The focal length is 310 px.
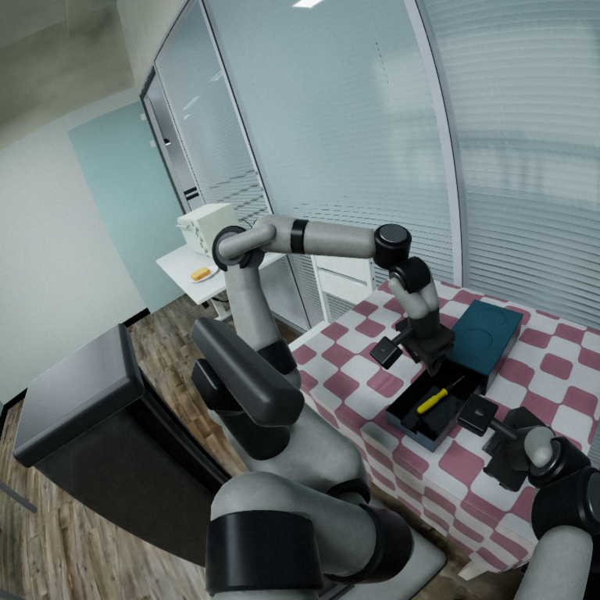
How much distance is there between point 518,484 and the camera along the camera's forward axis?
0.275 m

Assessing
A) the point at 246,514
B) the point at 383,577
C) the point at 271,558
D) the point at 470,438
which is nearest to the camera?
the point at 271,558

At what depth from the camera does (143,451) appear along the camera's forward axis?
19.9 cm

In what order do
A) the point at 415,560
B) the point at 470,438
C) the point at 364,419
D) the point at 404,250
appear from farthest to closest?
the point at 415,560 → the point at 364,419 → the point at 470,438 → the point at 404,250

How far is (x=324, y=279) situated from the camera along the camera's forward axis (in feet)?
4.583

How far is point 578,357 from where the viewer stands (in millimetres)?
535

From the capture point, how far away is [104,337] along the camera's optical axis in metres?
0.243

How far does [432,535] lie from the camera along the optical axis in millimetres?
877

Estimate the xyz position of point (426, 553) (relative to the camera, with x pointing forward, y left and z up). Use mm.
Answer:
(694, -409, -816)

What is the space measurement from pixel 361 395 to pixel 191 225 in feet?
4.956

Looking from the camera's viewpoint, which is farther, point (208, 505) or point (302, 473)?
point (302, 473)

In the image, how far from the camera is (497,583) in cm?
60.2

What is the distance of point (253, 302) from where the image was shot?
0.549 metres

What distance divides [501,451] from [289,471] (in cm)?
26.7

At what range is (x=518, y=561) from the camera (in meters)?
0.334

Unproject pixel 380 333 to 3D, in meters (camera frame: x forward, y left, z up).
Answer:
(0.873, -0.233, -0.097)

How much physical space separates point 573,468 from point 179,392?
7.388 ft

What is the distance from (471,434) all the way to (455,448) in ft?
0.154

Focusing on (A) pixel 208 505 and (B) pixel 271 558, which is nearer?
(B) pixel 271 558

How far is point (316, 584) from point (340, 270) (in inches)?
46.30

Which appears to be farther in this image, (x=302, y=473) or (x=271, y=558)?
(x=302, y=473)

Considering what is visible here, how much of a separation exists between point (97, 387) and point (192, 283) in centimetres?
149.9

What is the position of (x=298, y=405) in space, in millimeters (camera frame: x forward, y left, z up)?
(224, 1, -80)
